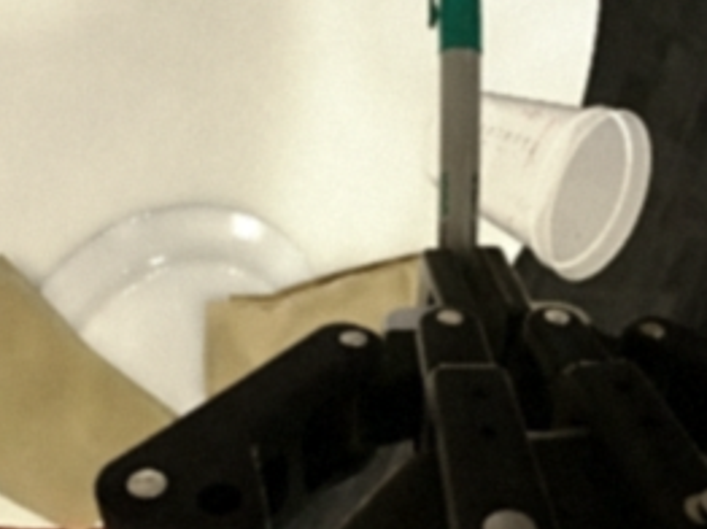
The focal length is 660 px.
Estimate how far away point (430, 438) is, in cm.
9.8
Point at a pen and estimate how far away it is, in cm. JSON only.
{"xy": [451, 60], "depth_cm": 17.3}
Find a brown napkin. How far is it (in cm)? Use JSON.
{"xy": [17, 360], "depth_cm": 28.9}
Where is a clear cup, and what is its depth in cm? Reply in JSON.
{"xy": [600, 155], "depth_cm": 37.2}
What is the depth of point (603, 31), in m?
1.588
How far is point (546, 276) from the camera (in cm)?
183.0
